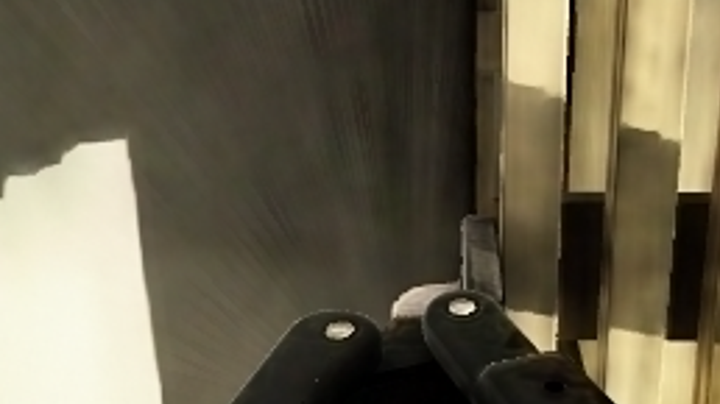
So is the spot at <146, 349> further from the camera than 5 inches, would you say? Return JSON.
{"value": true}

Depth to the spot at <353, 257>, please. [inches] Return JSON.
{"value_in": 13.3}

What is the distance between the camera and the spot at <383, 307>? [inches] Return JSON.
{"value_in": 14.5}

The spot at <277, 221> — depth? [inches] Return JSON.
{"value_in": 11.3}

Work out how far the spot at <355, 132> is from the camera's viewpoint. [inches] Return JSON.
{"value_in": 12.7}

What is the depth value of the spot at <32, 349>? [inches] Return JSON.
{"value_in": 8.3}

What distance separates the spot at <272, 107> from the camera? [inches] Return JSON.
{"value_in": 10.8}

